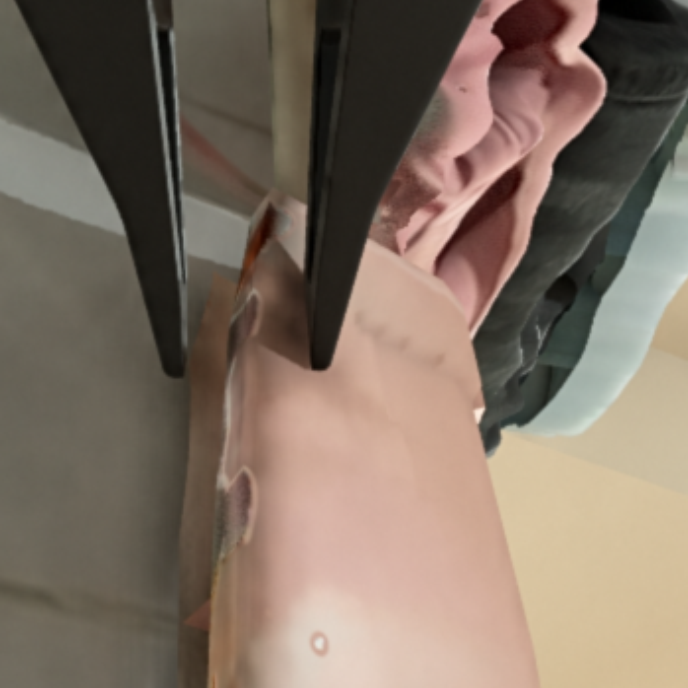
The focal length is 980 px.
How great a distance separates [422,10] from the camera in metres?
0.137

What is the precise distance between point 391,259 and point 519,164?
71 millimetres

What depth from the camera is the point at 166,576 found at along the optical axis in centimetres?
16.1

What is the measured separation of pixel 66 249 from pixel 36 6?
8.3 cm

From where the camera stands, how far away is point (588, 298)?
46.8 cm

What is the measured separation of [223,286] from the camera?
0.688 ft

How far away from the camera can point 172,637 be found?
15.4 centimetres

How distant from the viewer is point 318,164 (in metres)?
0.182

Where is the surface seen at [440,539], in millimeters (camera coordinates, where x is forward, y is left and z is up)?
(170, -16, -33)

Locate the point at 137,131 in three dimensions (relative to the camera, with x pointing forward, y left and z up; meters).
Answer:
(0.140, 0.030, 0.031)

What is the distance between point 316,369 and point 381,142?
4.5 cm

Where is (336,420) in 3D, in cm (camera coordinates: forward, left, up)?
(17.1, 0.2, -1.3)

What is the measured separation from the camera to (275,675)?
0.421 feet

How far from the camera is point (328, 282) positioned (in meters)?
0.164

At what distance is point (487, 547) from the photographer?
178 mm
